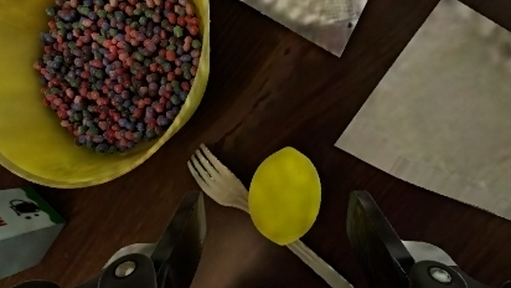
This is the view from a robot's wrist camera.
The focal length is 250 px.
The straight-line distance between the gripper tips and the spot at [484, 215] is 5.8 in.
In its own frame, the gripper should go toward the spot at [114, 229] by 5.3 in left and 3.1 in down.
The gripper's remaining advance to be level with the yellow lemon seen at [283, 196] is 1.1 in.
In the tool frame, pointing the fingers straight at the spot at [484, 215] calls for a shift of 5.4 in right and 1.4 in down.
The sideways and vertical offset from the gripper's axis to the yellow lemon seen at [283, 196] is 0.2 in right and 0.5 in down.
